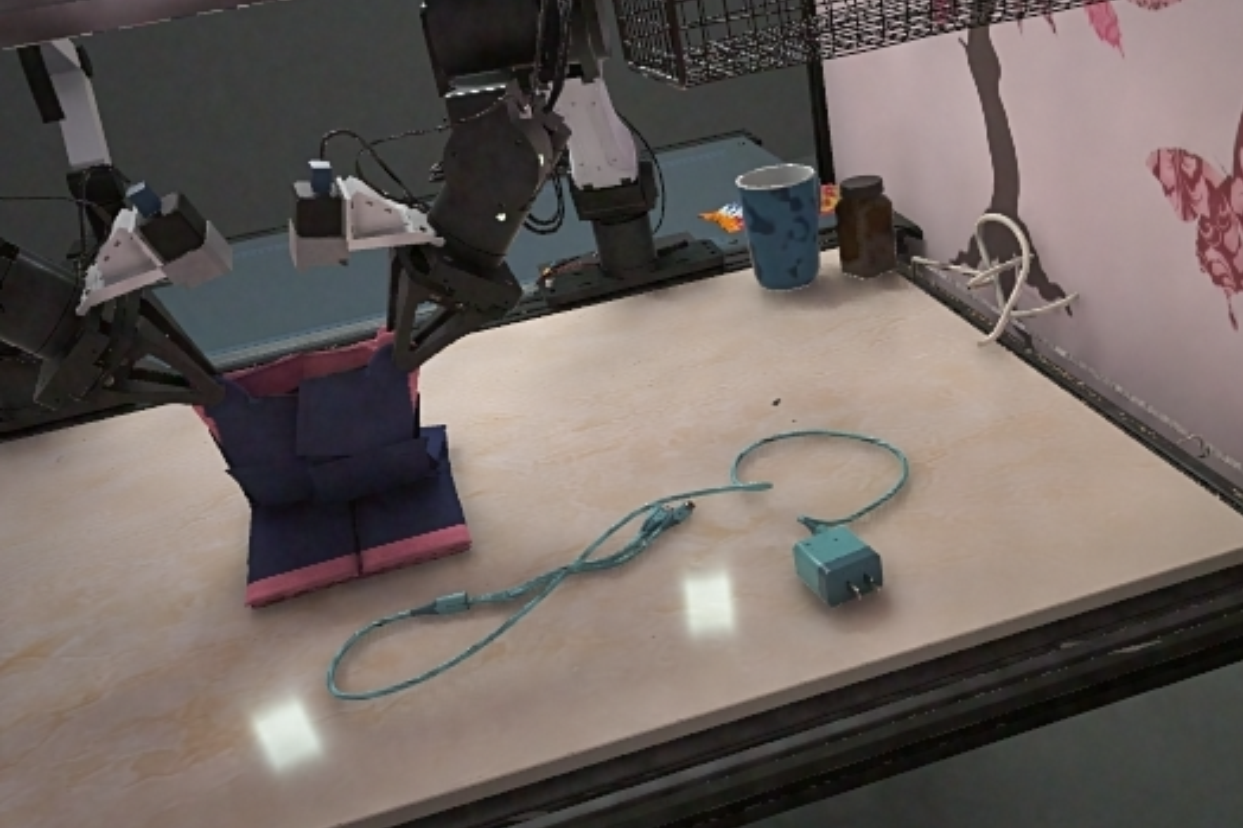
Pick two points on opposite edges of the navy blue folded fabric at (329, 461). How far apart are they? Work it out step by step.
Real size ~ 17.5 cm
Edges: (299, 351), (362, 578)
Size in pixels = sqrt((362 - 299)**2 + (578 - 351)**2) = 236 px
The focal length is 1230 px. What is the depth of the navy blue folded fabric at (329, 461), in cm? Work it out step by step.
Distance from the camera = focal length * real size / size in pixels = 1230 * 17.5 / 236 = 91.2 cm
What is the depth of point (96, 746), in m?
0.738
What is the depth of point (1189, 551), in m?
0.763
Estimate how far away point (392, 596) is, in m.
0.841
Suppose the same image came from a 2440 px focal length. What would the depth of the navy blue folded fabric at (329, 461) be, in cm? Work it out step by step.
Distance from the camera = focal length * real size / size in pixels = 2440 * 17.5 / 236 = 180.9 cm
